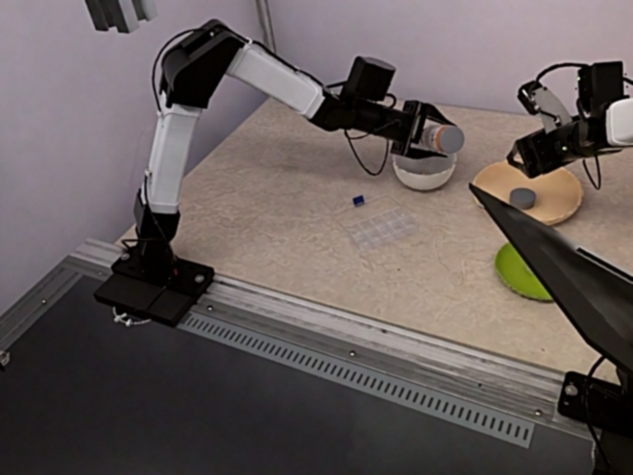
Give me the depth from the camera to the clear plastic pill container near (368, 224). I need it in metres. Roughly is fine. 1.2 m
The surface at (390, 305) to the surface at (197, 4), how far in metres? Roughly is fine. 0.9 m
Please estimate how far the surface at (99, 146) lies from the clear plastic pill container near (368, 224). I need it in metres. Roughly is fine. 0.6 m
